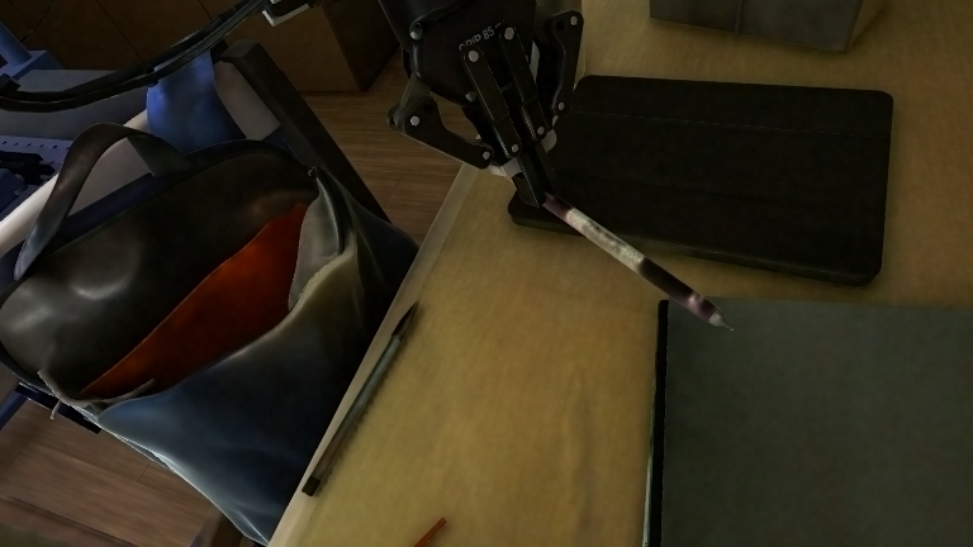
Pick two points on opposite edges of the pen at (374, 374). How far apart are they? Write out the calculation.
Real span ≈ 14.7 cm
Endpoints: (305, 495), (418, 300)
Span in pixels = sqrt((418 - 305)^2 + (495 - 300)^2) = 225 px
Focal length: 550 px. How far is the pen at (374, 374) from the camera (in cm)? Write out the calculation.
Distance = focal length * real span / span in pixels = 550 * 14.7 / 225 = 35.9 cm
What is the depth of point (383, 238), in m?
0.51
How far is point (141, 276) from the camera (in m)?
0.43
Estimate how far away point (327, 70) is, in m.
2.02
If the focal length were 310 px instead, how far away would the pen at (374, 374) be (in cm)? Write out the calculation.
Distance = focal length * real span / span in pixels = 310 * 14.7 / 225 = 20.3 cm
